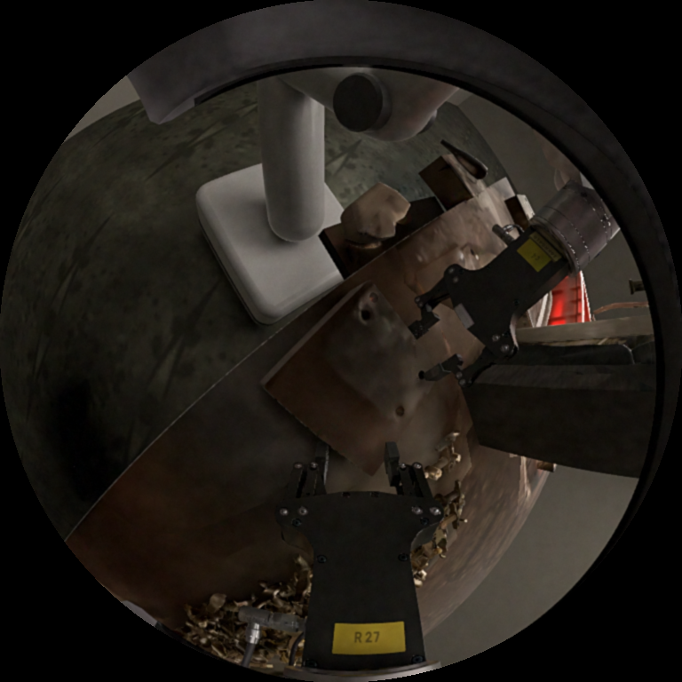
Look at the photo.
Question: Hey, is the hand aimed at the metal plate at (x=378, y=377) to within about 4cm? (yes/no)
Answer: no

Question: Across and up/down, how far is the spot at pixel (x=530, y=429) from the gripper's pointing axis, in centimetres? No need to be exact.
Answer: right: 21cm; down: 3cm

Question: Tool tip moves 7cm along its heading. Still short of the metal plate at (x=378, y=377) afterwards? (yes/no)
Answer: no

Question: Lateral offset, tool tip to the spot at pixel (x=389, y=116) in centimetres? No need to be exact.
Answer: right: 5cm

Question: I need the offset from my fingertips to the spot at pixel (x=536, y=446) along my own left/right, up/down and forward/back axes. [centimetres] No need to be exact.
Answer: right: 23cm; down: 5cm; forward: 3cm

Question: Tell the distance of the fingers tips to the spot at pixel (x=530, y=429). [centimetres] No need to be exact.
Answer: 22cm

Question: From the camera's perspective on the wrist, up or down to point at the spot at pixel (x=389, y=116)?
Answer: up

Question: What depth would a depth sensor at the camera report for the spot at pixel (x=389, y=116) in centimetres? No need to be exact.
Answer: 22cm

